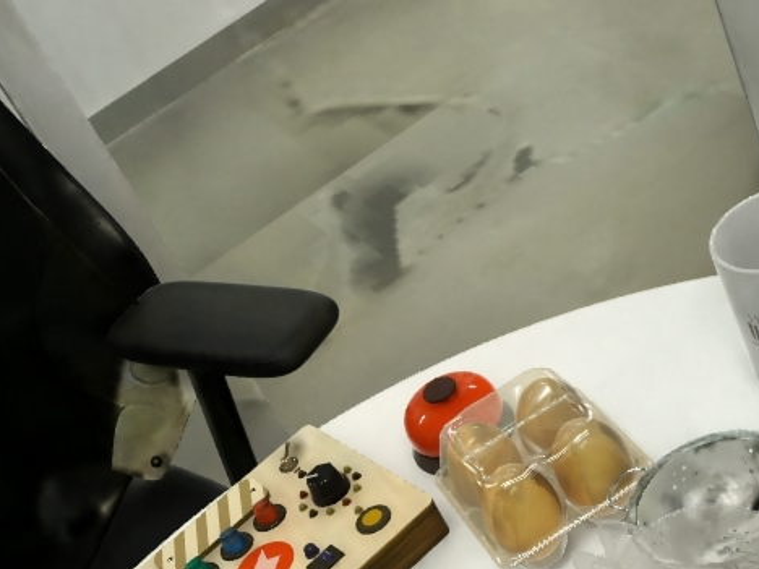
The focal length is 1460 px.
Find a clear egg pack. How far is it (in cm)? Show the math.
Position in the image: (510, 459)
Opposite edges: (465, 523), (608, 415)
Apparent size = √((608 − 465)² + (523 − 415)²) = 179 px
Physical size ≈ 10.5 cm
Distance from the camera = focal length × physical size / apparent size = 1460 × 10.5 / 179 = 85.6 cm
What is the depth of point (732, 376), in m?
0.89
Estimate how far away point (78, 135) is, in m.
1.75
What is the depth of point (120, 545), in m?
1.49
